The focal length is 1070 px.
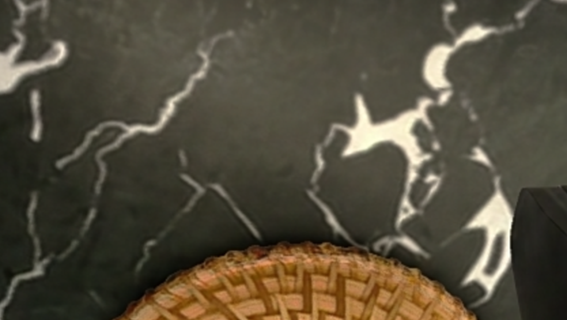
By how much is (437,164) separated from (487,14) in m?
0.04

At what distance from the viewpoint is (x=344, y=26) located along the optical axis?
22.5 centimetres

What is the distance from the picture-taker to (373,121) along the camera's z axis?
0.768 ft

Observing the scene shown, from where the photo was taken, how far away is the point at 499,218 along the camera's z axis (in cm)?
24.6

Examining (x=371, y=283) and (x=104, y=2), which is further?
(x=371, y=283)

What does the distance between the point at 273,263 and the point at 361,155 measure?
3.1 centimetres

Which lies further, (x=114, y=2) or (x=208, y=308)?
(x=208, y=308)

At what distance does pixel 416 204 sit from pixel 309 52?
44mm

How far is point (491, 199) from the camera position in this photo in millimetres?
244

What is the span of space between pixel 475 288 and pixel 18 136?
111mm

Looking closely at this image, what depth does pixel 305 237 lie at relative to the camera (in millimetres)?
244

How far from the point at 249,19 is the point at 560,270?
0.353 ft

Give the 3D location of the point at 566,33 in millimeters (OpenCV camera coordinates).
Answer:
(59, -27, 229)

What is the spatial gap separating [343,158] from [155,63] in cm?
4.7

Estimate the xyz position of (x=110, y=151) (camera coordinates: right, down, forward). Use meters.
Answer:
(-0.038, -0.002, 0.232)

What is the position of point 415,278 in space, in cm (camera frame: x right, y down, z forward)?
(3.0, 2.7, 24.4)

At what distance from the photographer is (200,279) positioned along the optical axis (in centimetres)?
23.9

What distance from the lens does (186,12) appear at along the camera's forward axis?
0.22 meters

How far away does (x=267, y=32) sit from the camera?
22.4cm

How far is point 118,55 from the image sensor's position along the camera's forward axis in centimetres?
22.3
